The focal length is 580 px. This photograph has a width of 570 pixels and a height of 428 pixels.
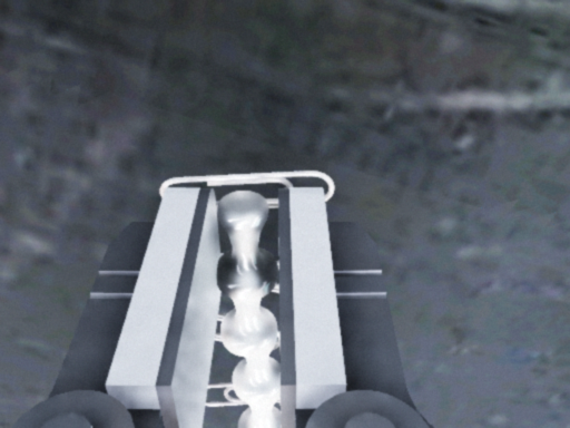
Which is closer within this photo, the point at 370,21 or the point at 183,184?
the point at 370,21

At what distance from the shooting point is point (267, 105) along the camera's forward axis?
12.6 cm

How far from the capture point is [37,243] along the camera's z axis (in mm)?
148

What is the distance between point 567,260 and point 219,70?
0.344ft

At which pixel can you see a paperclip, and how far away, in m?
[259, 178], 0.091 m

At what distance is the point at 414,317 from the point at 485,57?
7.8 centimetres

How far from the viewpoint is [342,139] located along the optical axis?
0.132 metres

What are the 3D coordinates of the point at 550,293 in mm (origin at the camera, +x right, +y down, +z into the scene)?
(75, 22, 164)

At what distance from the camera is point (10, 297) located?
159 mm

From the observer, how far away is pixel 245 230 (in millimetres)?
84

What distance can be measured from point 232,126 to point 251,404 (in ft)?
0.193

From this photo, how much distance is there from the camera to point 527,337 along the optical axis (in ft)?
0.574

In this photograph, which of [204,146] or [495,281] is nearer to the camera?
[204,146]

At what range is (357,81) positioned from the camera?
12.4cm

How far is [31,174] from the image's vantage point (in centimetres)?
13.5

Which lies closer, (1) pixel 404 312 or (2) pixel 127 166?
(2) pixel 127 166

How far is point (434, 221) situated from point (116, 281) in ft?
0.306

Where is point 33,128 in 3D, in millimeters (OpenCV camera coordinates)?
(-55, -19, 128)
